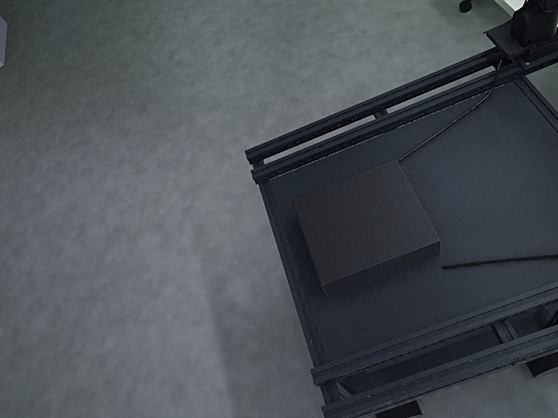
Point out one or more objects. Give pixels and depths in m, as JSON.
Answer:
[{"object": "thin dark rod", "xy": [494, 260], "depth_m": 0.917}]

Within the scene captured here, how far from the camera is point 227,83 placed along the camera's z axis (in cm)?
248.1

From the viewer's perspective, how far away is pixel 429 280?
94.2cm

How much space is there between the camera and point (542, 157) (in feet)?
3.299

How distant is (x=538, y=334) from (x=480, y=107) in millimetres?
566

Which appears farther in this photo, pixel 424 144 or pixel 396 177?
pixel 424 144

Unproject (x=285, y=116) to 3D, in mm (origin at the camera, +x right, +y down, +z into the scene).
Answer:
(34, -460, 2237)

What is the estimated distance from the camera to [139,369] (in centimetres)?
179.0

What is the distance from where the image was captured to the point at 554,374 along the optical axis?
4.546 feet

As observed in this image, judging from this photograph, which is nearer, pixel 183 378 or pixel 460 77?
pixel 460 77

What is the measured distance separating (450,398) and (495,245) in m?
0.729

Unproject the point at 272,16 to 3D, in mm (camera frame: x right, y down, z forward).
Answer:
(-41, -1142, 2666)

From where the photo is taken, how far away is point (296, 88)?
2.314m

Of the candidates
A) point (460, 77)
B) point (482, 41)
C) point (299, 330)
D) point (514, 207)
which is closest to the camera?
point (514, 207)

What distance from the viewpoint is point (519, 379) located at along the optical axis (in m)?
1.405

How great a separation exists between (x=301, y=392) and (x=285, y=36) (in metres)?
1.885

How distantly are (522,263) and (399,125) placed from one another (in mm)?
449

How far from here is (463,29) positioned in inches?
86.10
